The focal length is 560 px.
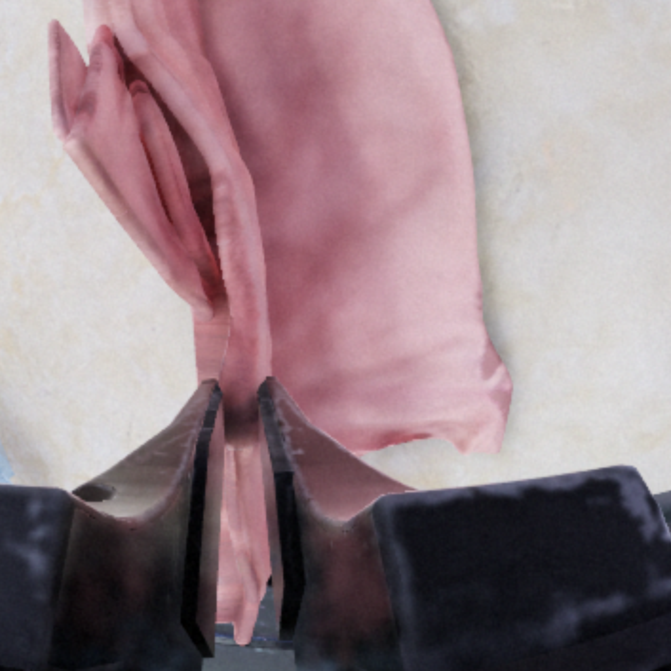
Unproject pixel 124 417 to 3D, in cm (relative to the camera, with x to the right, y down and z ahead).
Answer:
(-13.0, 5.3, 32.7)

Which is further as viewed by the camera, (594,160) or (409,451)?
(409,451)

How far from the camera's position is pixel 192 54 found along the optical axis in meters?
0.171

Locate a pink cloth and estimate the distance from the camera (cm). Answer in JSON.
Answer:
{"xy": [308, 6], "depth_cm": 18.9}

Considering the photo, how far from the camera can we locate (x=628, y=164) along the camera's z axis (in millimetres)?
204

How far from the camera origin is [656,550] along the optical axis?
1.18 inches

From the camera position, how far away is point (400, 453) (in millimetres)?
284

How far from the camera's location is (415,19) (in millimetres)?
189

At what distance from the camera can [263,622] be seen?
36.9 cm

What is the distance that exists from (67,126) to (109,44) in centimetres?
4.9

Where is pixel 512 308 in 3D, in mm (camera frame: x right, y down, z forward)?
(79, -11, 241)

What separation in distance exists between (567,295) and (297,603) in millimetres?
192

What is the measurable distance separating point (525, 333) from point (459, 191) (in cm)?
7.5

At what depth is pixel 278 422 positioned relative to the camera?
4.21 inches

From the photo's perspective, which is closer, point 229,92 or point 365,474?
point 365,474

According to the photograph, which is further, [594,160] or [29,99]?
[29,99]

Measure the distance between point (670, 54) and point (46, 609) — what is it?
25.4 centimetres

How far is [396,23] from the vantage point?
18.8cm
